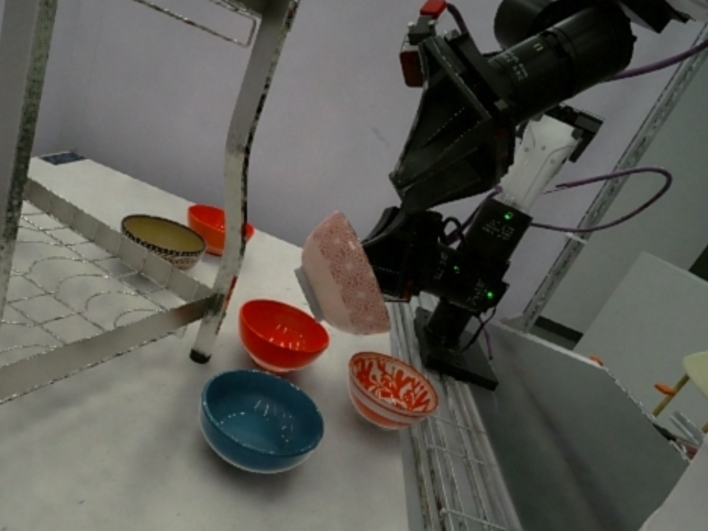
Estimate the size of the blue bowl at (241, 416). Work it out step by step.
Physical size ≈ 11.1 cm
Edges: (200, 402), (319, 442)
Size in pixels = √((319 − 200)² + (442 − 402)²) = 126 px
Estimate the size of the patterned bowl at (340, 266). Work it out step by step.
Physical size ≈ 9.9 cm
Edges: (315, 229), (361, 335)
Size in pixels = √((361 − 315)² + (335 − 229)²) = 116 px
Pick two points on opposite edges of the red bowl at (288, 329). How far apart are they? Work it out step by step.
Physical size ≈ 11.1 cm
Edges: (239, 336), (328, 336)
Size in pixels = 328 − 239 = 89 px
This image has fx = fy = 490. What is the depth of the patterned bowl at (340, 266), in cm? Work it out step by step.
Depth = focal length × physical size / size in pixels = 490 × 9.9 / 116 = 41.8 cm
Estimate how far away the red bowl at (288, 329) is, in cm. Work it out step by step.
Depth = focal length × physical size / size in pixels = 490 × 11.1 / 89 = 61.1 cm
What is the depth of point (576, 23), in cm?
37.4
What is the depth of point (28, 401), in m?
0.41
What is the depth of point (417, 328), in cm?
91.2
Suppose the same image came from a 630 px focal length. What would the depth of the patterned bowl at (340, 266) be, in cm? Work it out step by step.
Depth = focal length × physical size / size in pixels = 630 × 9.9 / 116 = 53.8 cm
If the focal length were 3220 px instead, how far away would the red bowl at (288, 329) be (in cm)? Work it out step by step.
Depth = focal length × physical size / size in pixels = 3220 × 11.1 / 89 = 401.6 cm
